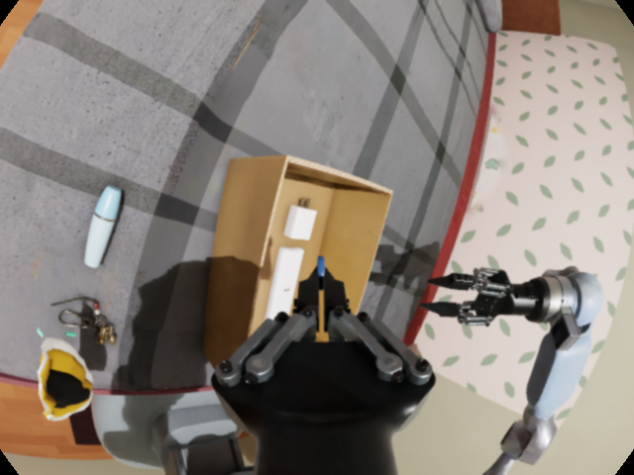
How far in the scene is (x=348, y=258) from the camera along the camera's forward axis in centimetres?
43.5

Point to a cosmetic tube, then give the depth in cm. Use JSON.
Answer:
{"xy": [105, 226], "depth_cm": 20.6}

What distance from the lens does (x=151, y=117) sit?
22.6cm

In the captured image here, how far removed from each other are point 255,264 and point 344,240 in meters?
0.219

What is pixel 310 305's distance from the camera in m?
0.143

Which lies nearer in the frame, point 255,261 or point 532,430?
point 255,261

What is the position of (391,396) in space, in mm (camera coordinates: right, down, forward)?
(28, 60, 85)

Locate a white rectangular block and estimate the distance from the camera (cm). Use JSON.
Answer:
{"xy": [283, 272], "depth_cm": 41.0}

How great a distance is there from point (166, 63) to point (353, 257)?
15.20 inches

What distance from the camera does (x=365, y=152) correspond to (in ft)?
1.619

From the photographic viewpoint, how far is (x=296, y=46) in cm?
31.6

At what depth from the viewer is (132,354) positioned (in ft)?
0.907

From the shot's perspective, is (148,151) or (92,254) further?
(148,151)

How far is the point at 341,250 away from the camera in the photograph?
1.461ft

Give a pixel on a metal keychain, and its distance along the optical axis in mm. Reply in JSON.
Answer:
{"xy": [112, 341], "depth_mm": 243}

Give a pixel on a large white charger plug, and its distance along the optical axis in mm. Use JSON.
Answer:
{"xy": [296, 223], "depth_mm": 385}

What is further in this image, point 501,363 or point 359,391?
point 501,363

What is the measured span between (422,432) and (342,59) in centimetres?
146.7

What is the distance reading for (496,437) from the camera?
2.402ft

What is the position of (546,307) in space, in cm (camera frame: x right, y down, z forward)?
(33.5, 10.2, 27.1)

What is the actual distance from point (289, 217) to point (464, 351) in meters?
1.054
